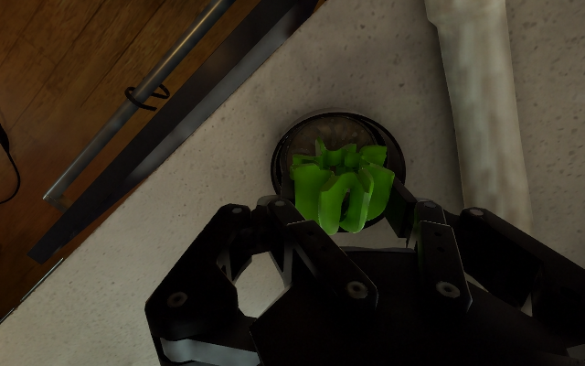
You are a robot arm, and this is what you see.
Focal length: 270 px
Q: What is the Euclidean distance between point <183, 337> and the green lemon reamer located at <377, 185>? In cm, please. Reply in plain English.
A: As the crow flies, point <183, 337> to the green lemon reamer located at <377, 185> is 11.9 cm.
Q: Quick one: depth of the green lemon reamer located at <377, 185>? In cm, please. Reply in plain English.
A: From the viewpoint of this photo, the green lemon reamer located at <377, 185> is 15.5 cm away.
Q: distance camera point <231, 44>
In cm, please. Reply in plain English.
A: The range from the camera to point <231, 44> is 21.6 cm.
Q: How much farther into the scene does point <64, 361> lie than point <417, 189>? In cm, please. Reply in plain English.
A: From the camera, point <64, 361> is more distant than point <417, 189> by 8.5 cm.
